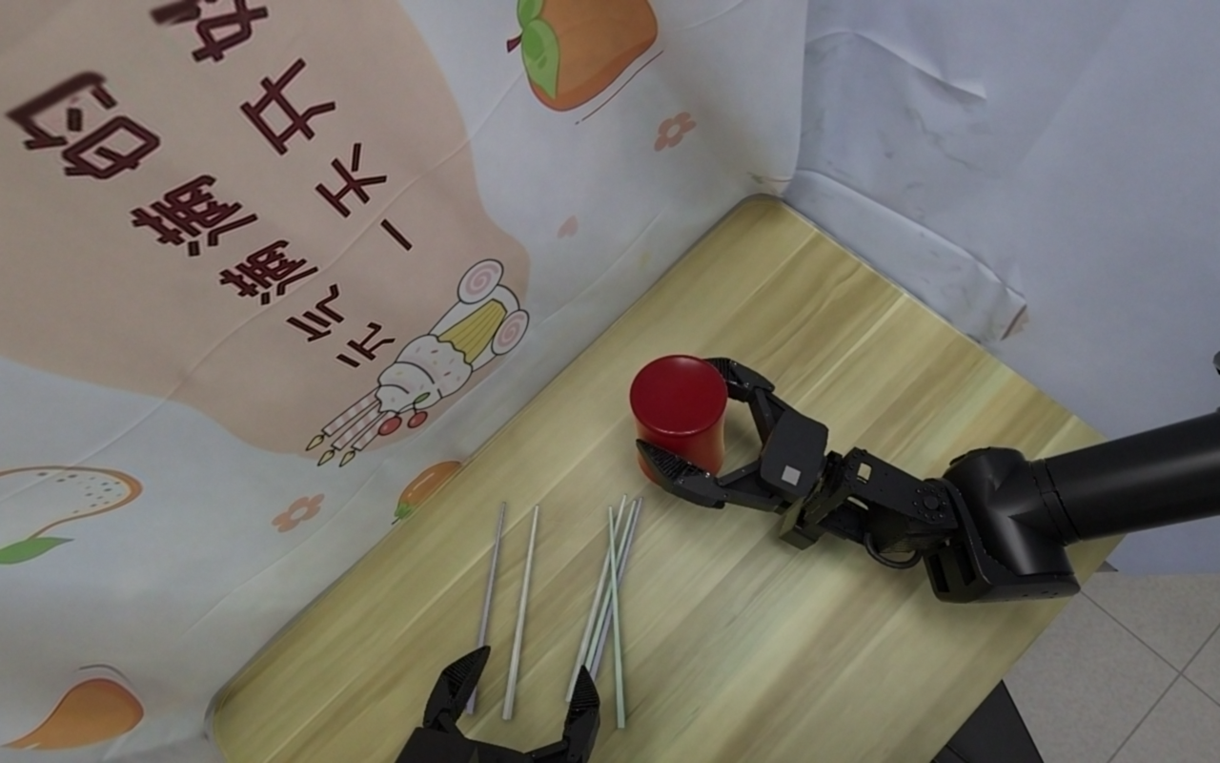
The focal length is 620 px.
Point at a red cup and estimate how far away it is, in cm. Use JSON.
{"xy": [696, 395], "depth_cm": 56.2}
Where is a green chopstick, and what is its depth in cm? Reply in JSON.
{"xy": [618, 665], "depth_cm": 69.8}
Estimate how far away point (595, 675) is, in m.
0.701
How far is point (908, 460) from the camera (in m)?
0.732
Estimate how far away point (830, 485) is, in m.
0.552
